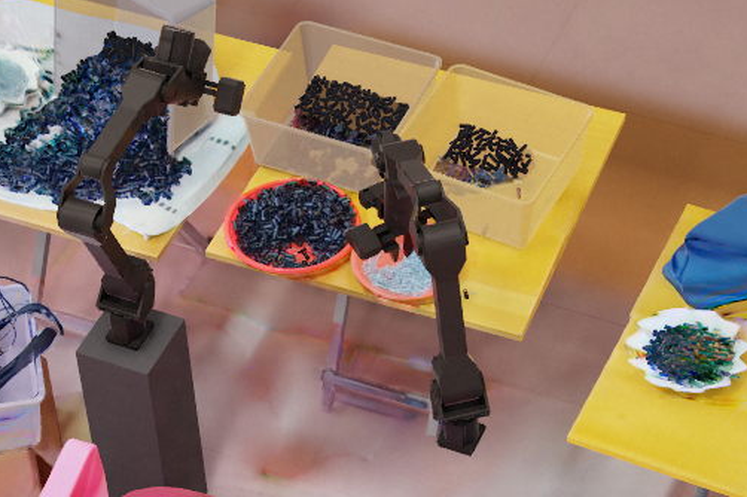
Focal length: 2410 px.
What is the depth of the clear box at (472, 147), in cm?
438.8
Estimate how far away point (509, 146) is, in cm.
447.0
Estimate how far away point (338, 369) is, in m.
4.675
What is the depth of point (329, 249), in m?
4.284
